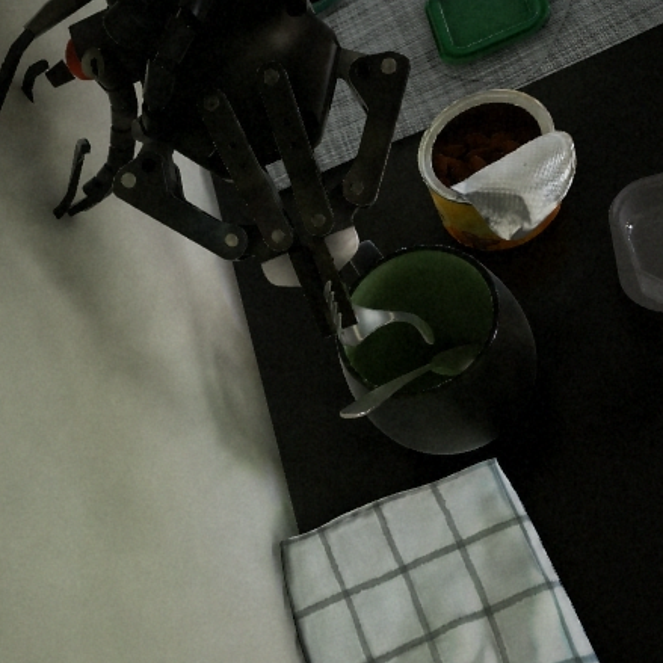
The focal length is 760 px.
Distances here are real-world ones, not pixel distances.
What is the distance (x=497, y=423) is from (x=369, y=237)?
0.661 ft

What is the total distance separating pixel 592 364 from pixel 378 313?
17.6cm

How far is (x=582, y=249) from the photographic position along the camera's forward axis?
495 millimetres

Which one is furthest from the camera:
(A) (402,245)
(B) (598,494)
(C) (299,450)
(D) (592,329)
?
(A) (402,245)

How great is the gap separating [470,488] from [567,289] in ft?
0.475

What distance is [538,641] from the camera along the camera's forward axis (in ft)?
1.281

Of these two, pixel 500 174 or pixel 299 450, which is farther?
pixel 299 450

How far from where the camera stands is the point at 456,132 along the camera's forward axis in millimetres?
524

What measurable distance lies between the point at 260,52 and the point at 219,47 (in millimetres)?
16

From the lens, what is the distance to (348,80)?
0.304 metres

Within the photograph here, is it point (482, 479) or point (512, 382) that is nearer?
point (512, 382)

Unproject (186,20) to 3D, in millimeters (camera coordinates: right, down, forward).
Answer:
(-51, -109, 267)

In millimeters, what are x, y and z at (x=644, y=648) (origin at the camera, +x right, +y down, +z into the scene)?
(161, 163, 389)

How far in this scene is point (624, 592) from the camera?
403 mm

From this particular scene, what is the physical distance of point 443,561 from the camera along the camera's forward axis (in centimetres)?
43.1

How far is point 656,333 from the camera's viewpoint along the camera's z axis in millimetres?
455

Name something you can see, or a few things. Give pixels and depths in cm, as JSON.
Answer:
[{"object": "clear plastic container", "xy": [635, 222], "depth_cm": 48.7}, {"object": "metal spoon", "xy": [465, 355], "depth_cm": 47.7}, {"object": "fork", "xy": [378, 317], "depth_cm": 35.2}, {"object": "opened food can", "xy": [514, 183], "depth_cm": 45.2}]

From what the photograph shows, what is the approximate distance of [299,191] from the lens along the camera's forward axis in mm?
300
